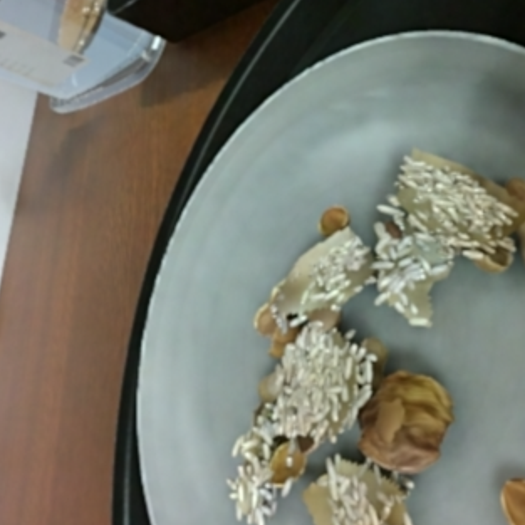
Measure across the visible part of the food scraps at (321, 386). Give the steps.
Actual span ≈ 3.0 cm
Endpoints: (310, 434), (335, 327)
Span in pixels = sqrt((335 - 310)^2 + (434 - 327)^2) = 110 px
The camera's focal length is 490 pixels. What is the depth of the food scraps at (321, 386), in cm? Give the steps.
Distance = focal length * actual span / span in pixels = 490 * 3.0 / 110 = 13.4 cm
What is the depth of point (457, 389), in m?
0.129
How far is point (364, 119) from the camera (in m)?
0.180
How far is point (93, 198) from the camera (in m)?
0.347
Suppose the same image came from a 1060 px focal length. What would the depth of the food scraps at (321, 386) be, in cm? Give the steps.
Distance = focal length * actual span / span in pixels = 1060 * 3.0 / 110 = 28.9 cm
